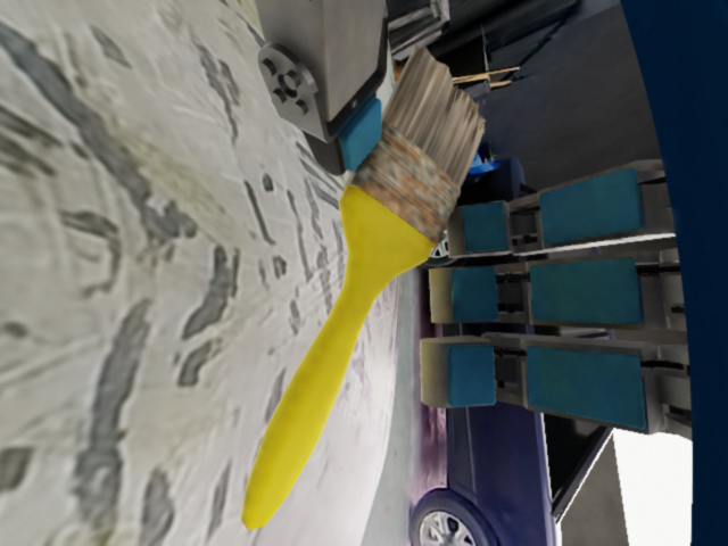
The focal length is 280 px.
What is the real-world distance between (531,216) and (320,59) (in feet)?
0.373

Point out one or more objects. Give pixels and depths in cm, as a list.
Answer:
- yellow handled paint brush (385, 192): 11.7 cm

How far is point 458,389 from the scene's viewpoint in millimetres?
106

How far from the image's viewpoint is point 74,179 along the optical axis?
0.129 m

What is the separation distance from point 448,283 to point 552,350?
0.144 ft

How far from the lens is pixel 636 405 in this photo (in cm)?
8.8

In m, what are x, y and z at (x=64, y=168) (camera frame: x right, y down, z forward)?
(-0.134, -0.047, 0.127)

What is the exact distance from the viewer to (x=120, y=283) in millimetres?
140

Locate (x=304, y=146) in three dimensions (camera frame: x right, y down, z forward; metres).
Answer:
(-0.055, -0.116, 0.260)

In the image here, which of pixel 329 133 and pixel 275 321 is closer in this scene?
pixel 329 133

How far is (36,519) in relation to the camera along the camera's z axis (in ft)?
0.372

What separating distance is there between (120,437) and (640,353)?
0.713ft

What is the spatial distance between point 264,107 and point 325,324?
19.8cm

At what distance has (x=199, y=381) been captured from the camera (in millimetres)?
168

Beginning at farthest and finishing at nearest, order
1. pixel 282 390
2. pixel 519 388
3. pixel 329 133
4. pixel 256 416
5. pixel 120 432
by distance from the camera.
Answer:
pixel 282 390
pixel 256 416
pixel 120 432
pixel 519 388
pixel 329 133

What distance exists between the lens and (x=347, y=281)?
11.6 centimetres

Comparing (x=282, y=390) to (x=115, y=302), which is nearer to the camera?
(x=115, y=302)

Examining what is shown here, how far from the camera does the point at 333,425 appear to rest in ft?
0.890
